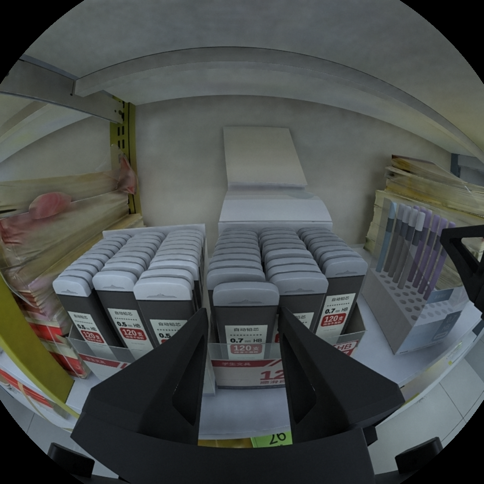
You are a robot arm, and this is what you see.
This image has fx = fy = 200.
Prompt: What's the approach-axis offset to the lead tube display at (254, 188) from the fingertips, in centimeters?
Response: 18.7 cm

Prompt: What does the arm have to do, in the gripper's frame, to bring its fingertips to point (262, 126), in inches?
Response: right by 1.4 in, up by 5.5 in, forward by 11.4 in

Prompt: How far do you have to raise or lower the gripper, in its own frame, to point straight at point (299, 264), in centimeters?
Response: up by 2.3 cm

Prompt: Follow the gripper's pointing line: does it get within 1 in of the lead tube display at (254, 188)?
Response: nope

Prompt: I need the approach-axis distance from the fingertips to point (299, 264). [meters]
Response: 0.016 m

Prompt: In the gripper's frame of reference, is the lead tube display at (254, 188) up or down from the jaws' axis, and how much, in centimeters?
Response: up by 3.9 cm

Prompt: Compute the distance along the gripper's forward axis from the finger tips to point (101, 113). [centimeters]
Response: 16.8 cm

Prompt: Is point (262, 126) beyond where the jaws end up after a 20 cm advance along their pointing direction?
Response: yep

